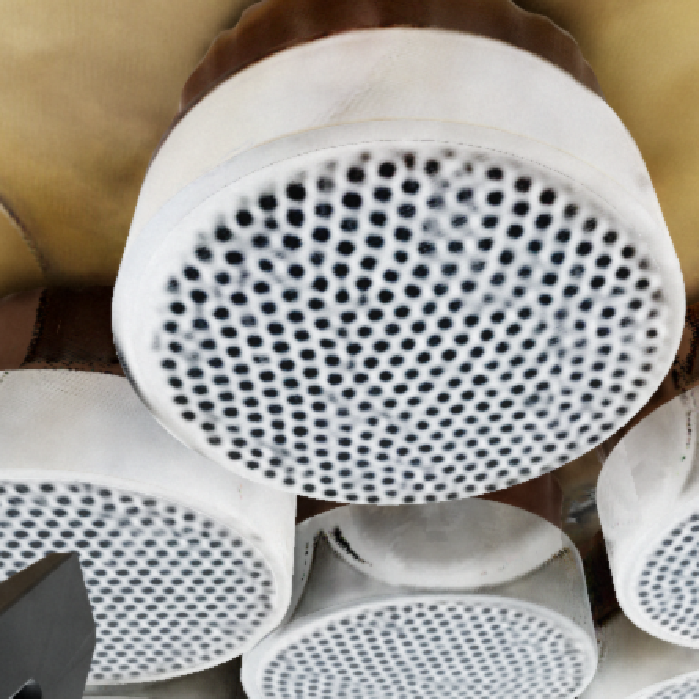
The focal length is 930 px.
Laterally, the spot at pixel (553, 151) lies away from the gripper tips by 1.3 cm to the right.
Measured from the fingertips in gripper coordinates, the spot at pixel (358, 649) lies 2.2 cm to the left, 7.9 cm down and 6.5 cm forward.
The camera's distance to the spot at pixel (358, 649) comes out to 20.9 cm.
